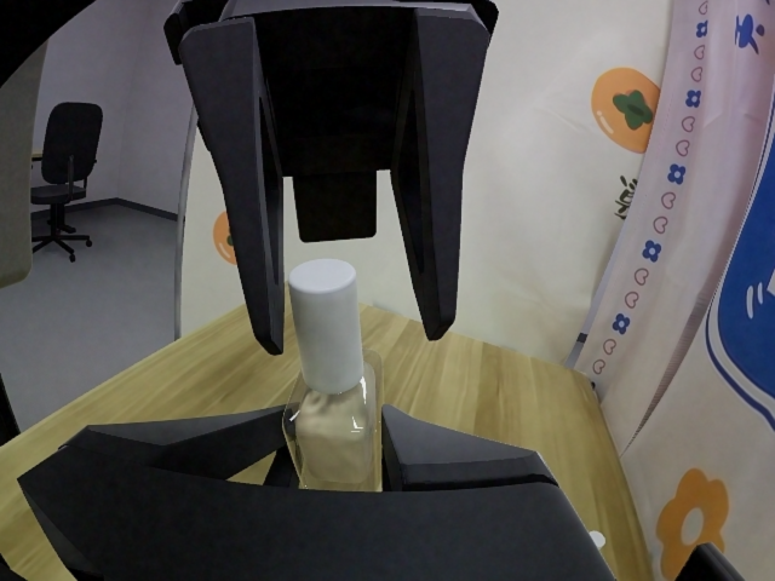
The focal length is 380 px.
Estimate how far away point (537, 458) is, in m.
0.043
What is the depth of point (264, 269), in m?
0.071
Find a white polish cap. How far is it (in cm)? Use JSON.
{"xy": [329, 281], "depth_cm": 7.9}
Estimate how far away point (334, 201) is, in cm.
18.6
